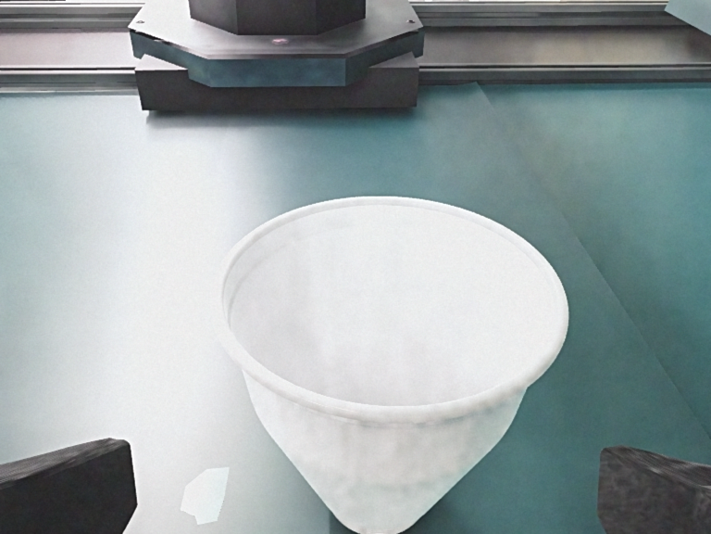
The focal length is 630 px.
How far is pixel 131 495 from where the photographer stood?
0.097 metres

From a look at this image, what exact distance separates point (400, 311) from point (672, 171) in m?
0.257

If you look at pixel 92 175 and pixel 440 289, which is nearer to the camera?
pixel 440 289

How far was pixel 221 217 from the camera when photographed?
12.62 inches

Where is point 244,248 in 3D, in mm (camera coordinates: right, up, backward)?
(-27, 4, -156)

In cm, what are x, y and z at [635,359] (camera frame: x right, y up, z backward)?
(10.6, -3.5, -23.9)

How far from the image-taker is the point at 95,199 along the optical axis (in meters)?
0.333

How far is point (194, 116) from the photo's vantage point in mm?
427

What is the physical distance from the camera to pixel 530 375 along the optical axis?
121mm

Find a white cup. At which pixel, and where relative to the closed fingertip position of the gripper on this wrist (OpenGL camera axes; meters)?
(359,308), offset (0.001, 0.017, -0.095)

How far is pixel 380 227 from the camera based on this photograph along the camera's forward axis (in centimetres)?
17.9

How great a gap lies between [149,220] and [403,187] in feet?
0.441

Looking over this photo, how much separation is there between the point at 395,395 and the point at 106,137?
288 mm

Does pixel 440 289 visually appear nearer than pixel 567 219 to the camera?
Yes

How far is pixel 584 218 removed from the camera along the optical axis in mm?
325

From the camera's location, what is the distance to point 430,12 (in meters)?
0.612

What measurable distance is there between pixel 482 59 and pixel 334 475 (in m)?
0.474

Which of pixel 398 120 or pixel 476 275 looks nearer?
pixel 476 275
